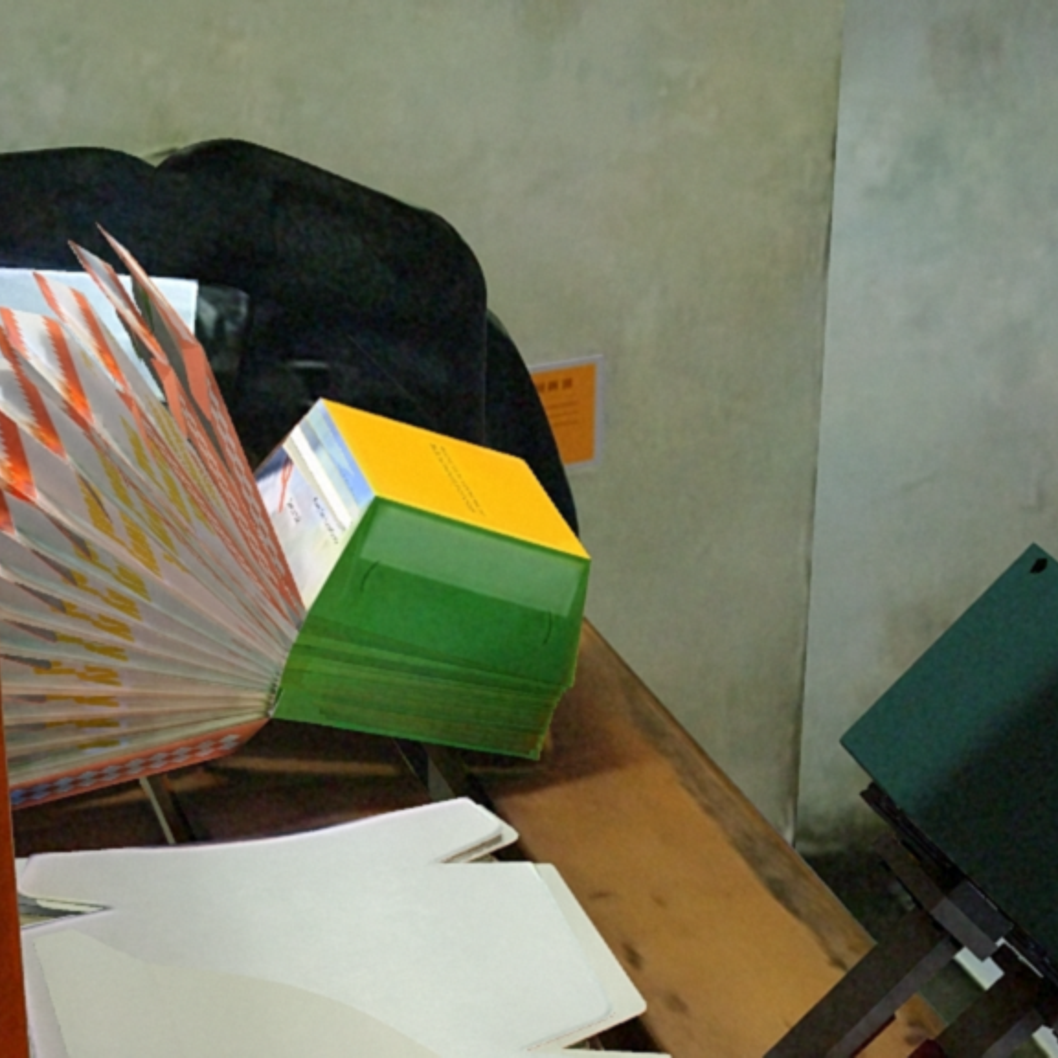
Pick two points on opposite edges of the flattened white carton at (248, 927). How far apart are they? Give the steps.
Real size ≈ 17.5 cm
Endpoints: (28, 927), (569, 927)
Size in the image = 569 - 28 = 541 px
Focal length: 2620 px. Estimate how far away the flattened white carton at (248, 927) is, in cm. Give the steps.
Depth = focal length × real size / size in the image = 2620 × 17.5 / 541 = 84.8 cm
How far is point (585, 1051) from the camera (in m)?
0.78
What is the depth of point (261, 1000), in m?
0.81
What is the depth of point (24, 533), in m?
0.90
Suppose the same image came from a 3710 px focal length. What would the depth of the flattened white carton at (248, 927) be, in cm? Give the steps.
Depth = focal length × real size / size in the image = 3710 × 17.5 / 541 = 120.0 cm
